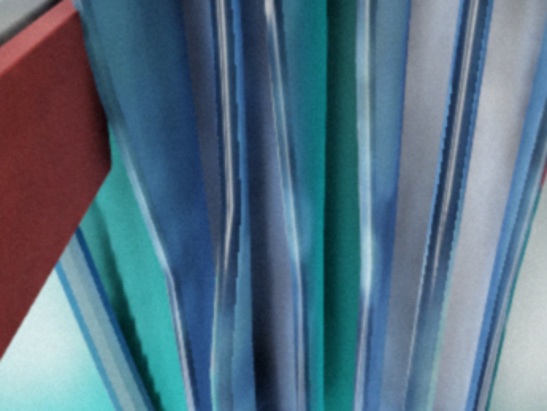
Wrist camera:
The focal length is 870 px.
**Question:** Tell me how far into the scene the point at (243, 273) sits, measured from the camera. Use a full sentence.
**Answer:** Measured from the camera, the point at (243, 273) is 11 cm away.

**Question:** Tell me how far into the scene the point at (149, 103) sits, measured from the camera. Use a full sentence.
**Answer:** Measured from the camera, the point at (149, 103) is 11 cm away.

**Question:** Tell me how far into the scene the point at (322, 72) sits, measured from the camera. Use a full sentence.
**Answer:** Measured from the camera, the point at (322, 72) is 12 cm away.

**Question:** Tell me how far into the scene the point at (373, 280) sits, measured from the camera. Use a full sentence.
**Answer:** Measured from the camera, the point at (373, 280) is 11 cm away.

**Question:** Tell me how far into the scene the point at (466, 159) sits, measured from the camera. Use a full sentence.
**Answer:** Measured from the camera, the point at (466, 159) is 11 cm away.

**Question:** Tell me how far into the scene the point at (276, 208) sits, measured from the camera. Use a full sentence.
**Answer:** Measured from the camera, the point at (276, 208) is 13 cm away.

